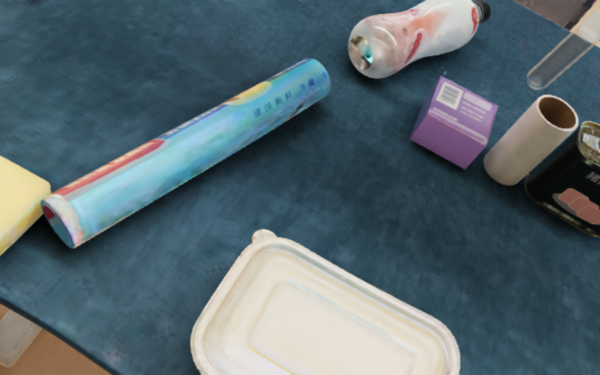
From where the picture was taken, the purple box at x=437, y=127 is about 57 cm away.
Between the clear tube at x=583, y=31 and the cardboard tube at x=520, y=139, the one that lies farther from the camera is the cardboard tube.
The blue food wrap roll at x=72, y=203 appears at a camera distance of 41 cm.
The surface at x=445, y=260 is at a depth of 53 cm.
